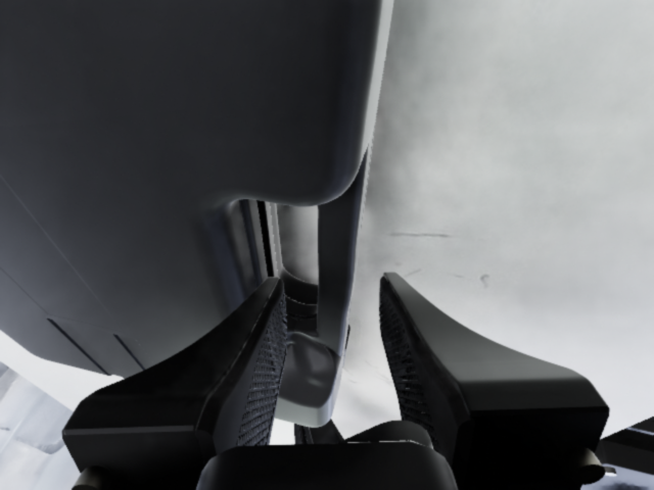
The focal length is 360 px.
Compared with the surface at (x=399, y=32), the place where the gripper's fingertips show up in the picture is lower.
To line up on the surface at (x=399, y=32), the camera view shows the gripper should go up.
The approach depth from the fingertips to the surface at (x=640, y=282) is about 3.0 cm.
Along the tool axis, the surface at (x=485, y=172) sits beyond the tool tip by 2.8 cm.
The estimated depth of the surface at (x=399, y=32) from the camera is 10.8 cm.
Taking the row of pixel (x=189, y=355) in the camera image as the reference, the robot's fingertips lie above it.
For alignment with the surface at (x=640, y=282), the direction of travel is right.
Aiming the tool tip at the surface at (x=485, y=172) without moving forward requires 5.7 cm to the right and 3.6 cm up.
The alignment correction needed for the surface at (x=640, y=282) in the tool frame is 13.2 cm to the right and 1.2 cm down.
